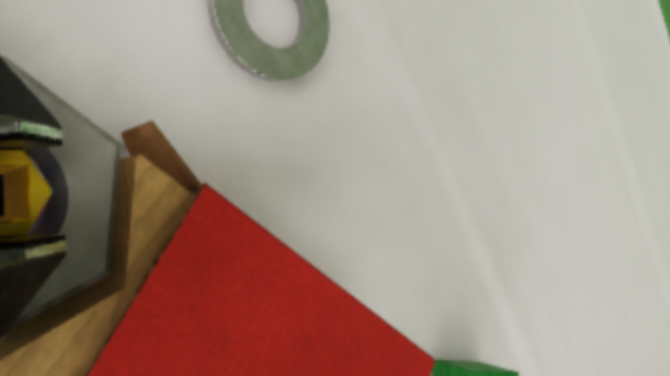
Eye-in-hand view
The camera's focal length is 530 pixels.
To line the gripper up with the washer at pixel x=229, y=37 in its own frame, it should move 0.038 meters right and 0.084 meters up.
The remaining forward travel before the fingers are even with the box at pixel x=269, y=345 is 0.066 meters.
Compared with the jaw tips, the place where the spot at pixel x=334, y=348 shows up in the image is lower.
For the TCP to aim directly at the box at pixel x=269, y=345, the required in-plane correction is 0.067 meters right and 0.063 meters down.
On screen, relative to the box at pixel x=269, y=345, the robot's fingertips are higher.
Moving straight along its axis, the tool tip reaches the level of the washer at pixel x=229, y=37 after 0.129 meters.
